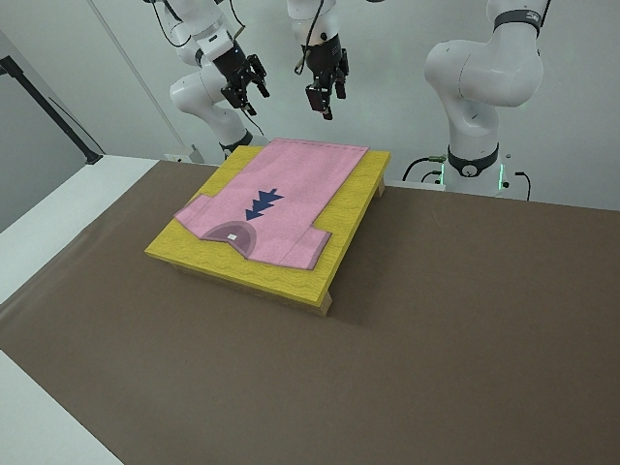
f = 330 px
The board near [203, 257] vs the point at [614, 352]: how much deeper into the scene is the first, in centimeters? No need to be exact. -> Roughly 25 cm
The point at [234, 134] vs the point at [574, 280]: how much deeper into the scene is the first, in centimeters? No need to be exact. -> Roughly 61 cm
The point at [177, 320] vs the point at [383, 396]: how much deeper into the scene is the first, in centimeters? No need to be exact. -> Roughly 23 cm
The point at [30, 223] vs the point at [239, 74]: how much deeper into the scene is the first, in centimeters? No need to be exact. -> Roughly 52 cm
